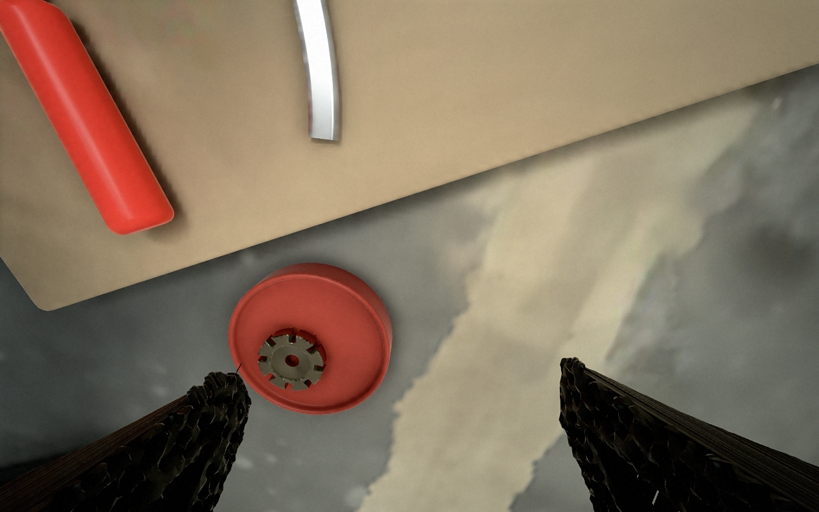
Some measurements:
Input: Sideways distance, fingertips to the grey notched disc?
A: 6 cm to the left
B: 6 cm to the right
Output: A
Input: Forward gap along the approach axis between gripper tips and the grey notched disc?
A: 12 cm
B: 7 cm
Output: B
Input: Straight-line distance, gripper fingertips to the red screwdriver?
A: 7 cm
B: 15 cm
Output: B
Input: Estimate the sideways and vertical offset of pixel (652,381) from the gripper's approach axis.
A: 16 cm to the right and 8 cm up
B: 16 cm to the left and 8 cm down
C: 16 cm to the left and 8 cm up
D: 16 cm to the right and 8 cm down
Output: D
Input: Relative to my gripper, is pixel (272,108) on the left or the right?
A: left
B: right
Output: A
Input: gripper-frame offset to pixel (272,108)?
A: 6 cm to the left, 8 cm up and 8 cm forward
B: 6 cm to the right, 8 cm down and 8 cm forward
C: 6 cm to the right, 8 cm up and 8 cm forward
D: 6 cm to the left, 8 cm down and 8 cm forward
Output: A
